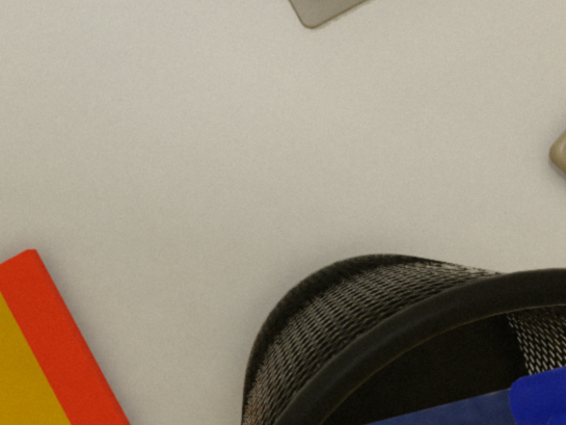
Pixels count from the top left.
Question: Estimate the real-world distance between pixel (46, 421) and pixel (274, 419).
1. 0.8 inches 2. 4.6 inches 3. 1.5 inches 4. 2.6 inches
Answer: 2.

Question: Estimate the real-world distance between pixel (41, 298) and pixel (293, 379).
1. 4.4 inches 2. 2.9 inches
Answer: 1.

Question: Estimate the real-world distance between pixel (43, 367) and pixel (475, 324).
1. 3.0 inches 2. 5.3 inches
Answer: 2.

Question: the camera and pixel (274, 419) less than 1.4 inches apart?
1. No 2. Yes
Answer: 1.

